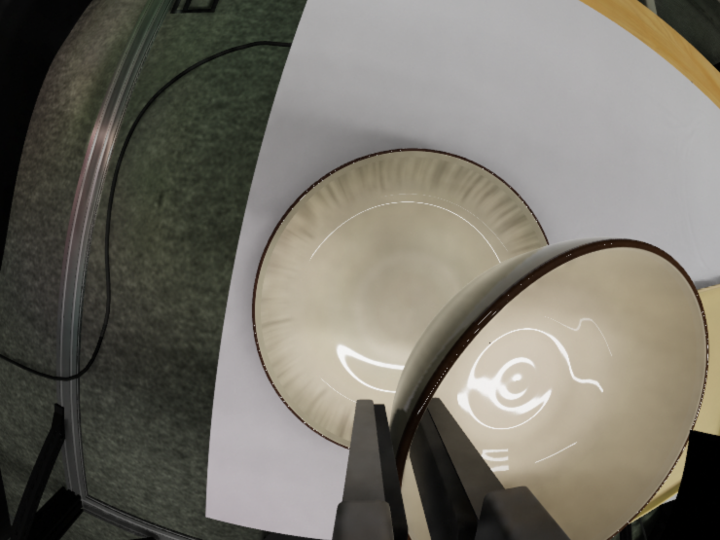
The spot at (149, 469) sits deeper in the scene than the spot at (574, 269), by 69.6 centimeters.
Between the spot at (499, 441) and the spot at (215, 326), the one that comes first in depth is the spot at (499, 441).
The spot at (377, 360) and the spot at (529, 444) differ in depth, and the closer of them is the spot at (529, 444).
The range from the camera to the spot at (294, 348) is 20.5 centimeters.
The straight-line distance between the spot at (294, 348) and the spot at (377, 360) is 5.1 centimeters.
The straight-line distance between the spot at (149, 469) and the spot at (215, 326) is 51.0 centimeters.
